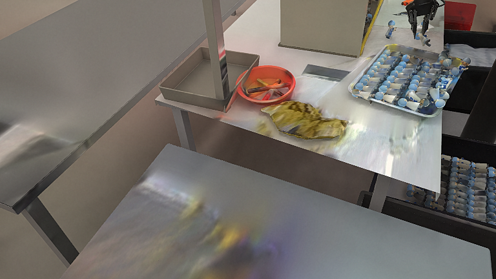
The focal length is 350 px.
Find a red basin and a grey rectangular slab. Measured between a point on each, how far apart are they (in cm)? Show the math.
Red basin: at (258, 85), depth: about 110.8 cm
Grey rectangular slab: at (318, 70), depth: about 115.6 cm
Offset in the image plane: about 21.1 cm
Depth offset = 115.6 - 110.8 = 4.8 cm
Total distance = sqrt(offset in the image plane^2 + depth offset^2) = sqrt(21.1^2 + 4.8^2) = 21.6 cm
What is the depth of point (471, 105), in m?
1.748
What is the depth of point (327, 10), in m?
1.143
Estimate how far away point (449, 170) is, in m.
1.266
